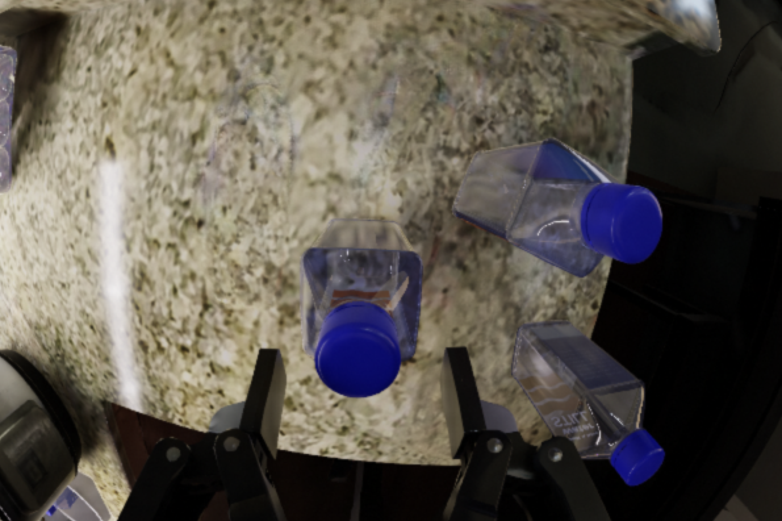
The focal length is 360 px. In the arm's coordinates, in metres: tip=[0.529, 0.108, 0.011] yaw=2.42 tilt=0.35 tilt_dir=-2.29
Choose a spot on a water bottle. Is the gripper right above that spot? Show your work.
Water bottle: pixel (576, 411)
Going straight down, the gripper lands at: (364, 335)
Gap right in the image ≈ 0.142 m
Gap up in the image ≈ -0.077 m
Image right, in the arm's axes = (cos(yaw), sin(yaw)) = (cos(2.42), sin(2.42)) = (-0.751, 0.661)
Image up, in the arm's axes = (-sin(yaw), cos(yaw)) = (-0.661, -0.751)
Move = gap right · image right + gap up · image up = 0.142 · (-0.751, 0.661) + (-0.077) · (-0.661, -0.751) = (-0.056, 0.152) m
Goal = tip + move = (0.529, 0.108) + (-0.056, 0.152) = (0.473, 0.260) m
Length of the move = √((-0.056)² + 0.152²) = 0.162 m
Lined up (within 0.02 m)? 0.162 ≥ 0.02, so no
